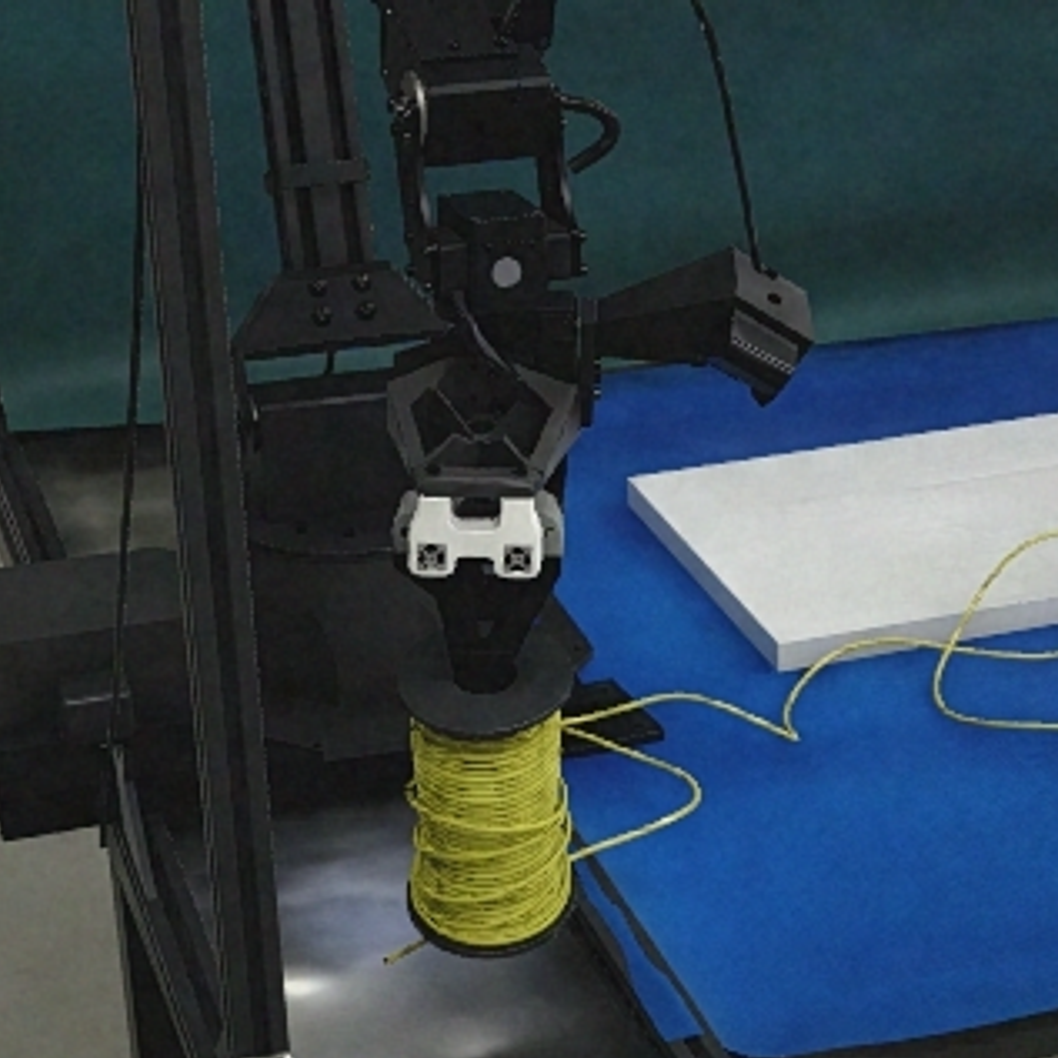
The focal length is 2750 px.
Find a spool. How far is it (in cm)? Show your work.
Pixel: (478, 792)
Endpoints: (485, 694), (489, 957)
Span in pixels = √((489 - 485)² + (957 - 694)²) = 263 px
Physical span ≈ 10.2 cm
Distance from the camera = focal length · physical span / span in pixels = 2750 · 10.2 / 263 = 106.7 cm
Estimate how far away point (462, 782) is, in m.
1.008
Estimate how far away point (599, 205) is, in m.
1.675
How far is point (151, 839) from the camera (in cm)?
118.6
